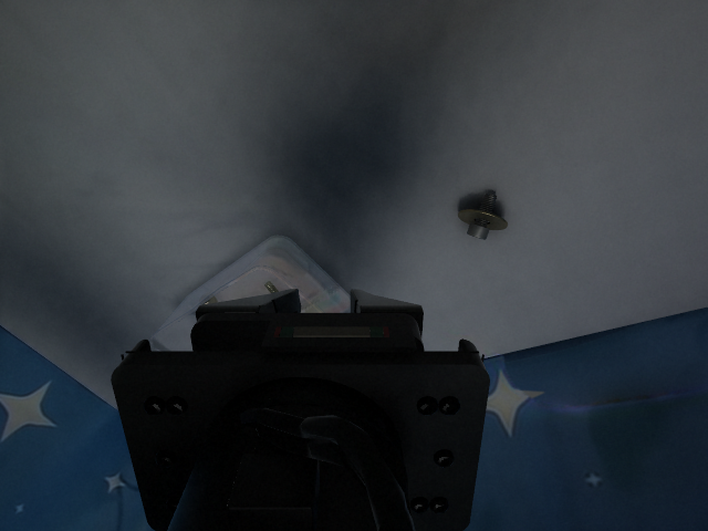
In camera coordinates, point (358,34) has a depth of 234 millimetres.
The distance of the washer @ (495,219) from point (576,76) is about 88 millimetres.
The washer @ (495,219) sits 273 millimetres from the camera.
